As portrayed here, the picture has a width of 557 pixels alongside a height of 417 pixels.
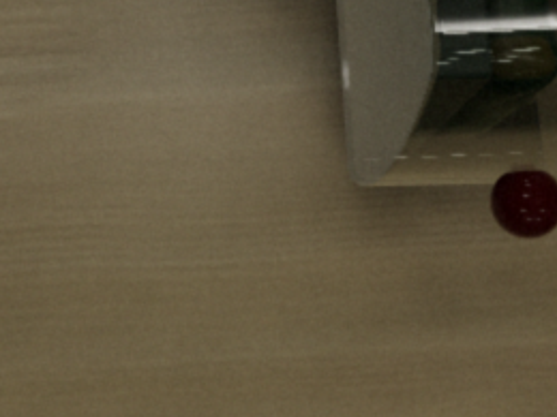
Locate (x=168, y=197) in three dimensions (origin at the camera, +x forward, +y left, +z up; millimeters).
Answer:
(270, 34, 3)

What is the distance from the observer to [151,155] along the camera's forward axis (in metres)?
0.271

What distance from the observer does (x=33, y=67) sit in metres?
0.272

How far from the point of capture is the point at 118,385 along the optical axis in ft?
0.864

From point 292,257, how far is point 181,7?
0.086 meters

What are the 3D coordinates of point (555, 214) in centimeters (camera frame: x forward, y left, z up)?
(20.0, -6.0, -0.1)

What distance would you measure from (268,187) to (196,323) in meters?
0.046

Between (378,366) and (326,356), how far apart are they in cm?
1.5

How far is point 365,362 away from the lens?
267mm

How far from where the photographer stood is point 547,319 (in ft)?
0.890

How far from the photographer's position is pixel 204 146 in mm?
272

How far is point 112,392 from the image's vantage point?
0.263m

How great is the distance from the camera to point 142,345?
0.869ft

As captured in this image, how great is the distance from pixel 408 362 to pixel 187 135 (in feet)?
0.308

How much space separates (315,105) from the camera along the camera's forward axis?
10.83 inches

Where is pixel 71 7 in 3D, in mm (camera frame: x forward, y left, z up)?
(275, 66, 64)
